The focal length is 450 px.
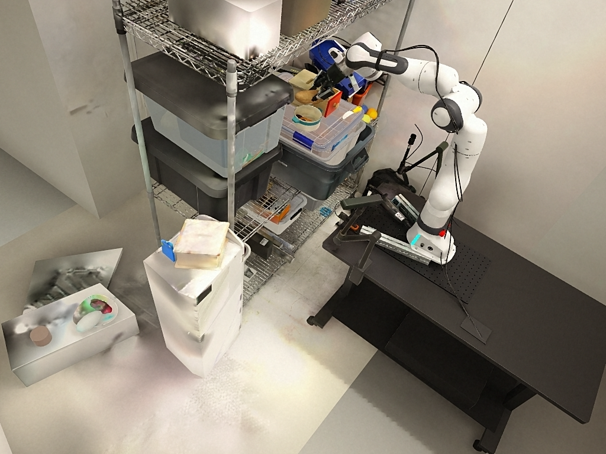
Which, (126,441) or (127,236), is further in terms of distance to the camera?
(127,236)

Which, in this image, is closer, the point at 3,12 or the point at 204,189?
the point at 204,189

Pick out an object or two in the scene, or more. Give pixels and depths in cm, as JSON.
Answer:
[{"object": "brown oval toy", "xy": [302, 98], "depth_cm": 187.7}, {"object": "clear plastic container", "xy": [338, 126], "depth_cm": 203.7}, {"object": "white bowl", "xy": [313, 125], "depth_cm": 195.4}, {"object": "wooden box", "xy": [208, 240], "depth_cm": 168.8}, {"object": "dark grey bin", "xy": [312, 170], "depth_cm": 204.8}]

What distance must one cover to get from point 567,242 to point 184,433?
2.304 meters

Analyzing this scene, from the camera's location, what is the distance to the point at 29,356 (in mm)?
1999

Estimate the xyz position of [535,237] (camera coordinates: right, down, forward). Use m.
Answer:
(1.392, 0.062, 2.666)

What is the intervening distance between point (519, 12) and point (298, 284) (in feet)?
5.861

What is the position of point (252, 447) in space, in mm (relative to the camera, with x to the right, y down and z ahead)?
(-232, 1023, 2066)

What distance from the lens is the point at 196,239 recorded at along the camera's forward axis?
5.530 ft

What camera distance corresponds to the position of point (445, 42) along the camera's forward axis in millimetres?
2292

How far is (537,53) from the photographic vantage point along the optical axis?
2081 millimetres

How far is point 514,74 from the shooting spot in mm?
2194

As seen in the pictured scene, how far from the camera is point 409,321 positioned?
240.8 centimetres

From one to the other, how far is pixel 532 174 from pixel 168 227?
2.164 meters

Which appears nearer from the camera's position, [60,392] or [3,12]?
[3,12]

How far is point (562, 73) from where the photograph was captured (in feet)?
6.799

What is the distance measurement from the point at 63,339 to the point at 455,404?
1927 millimetres

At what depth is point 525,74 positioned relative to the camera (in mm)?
2165
